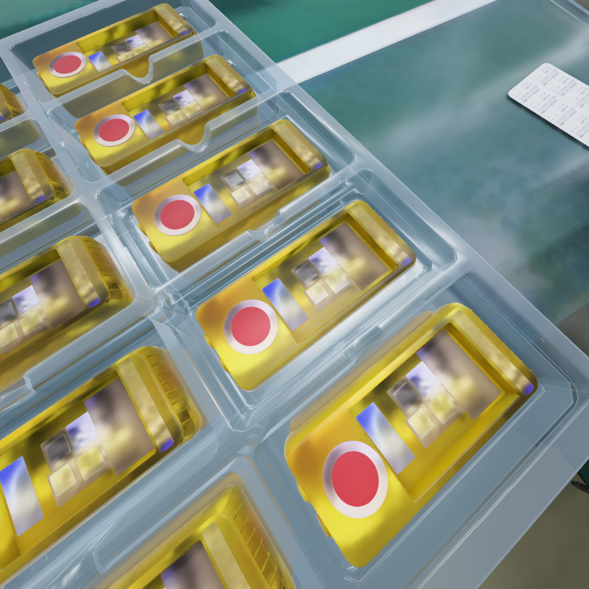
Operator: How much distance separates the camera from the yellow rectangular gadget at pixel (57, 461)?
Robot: 11.3 cm.
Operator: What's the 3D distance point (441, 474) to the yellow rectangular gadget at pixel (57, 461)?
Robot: 20.2 cm.
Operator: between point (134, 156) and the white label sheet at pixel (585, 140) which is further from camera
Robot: The white label sheet at pixel (585, 140).
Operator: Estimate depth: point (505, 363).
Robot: 11.7 cm.
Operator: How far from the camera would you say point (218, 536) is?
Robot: 9.8 cm.
